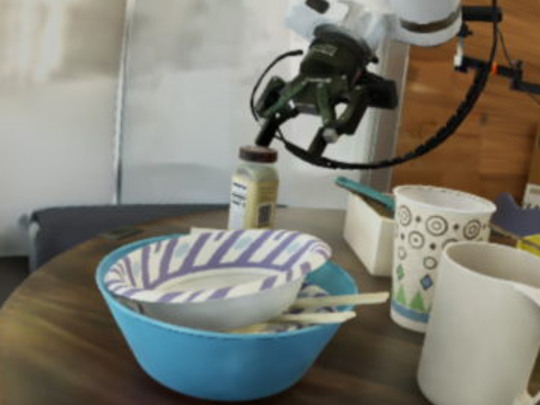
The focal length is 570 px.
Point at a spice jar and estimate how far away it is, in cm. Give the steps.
Location: (245, 212)
Edges: (231, 195), (277, 199)
Size in pixels = sqrt((277 - 231)**2 + (199 - 195)**2) = 46 px
Actual size ~ 5.4 cm
Distance from the camera = focal length * actual size / size in pixels = 570 * 5.4 / 46 = 66.9 cm
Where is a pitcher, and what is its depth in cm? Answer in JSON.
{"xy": [478, 283], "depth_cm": 33.0}
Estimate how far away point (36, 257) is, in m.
1.508
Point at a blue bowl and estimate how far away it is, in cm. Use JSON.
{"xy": [201, 358], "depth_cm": 31.2}
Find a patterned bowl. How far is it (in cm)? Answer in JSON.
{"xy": [171, 283], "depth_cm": 41.6}
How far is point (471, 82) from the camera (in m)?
2.340
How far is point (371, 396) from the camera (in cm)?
37.5
